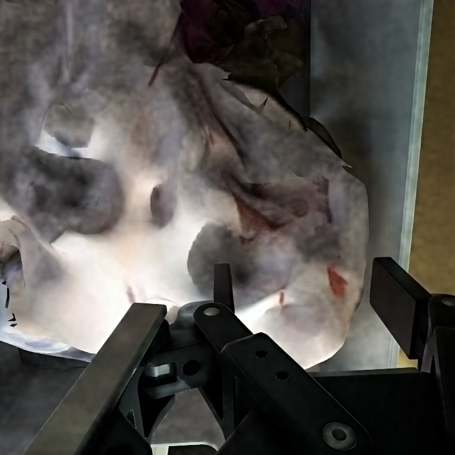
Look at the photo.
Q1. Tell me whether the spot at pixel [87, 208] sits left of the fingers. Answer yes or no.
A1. Yes

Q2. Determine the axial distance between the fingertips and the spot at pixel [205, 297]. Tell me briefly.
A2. Still 0.016 metres.

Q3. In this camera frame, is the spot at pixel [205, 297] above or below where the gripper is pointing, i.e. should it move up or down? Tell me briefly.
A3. Move down in the image.

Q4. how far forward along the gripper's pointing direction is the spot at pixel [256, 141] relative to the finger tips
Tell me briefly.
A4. Around 0.034 metres forward.

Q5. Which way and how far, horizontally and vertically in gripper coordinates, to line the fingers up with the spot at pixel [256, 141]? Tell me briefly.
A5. Move the gripper 0.017 metres left and 0.054 metres up.

